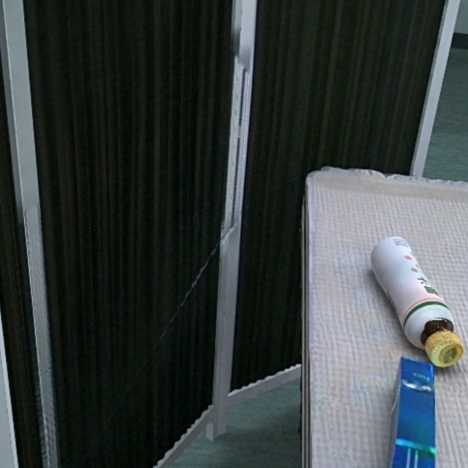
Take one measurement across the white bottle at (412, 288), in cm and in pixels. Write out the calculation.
Actual size ≈ 5.4 cm
Endpoints: (391, 302), (427, 279)
Apparent size = √((427 − 391)² + (302 − 279)²) = 43 px
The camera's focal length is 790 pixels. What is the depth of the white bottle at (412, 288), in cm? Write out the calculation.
Depth = focal length × actual size ÷ apparent size = 790 × 5.4 ÷ 43 = 99.2 cm
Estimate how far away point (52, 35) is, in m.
0.859
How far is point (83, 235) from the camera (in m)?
1.048
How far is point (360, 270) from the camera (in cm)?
110.7
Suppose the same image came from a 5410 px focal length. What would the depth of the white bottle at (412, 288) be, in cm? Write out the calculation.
Depth = focal length × actual size ÷ apparent size = 5410 × 5.4 ÷ 43 = 679.4 cm
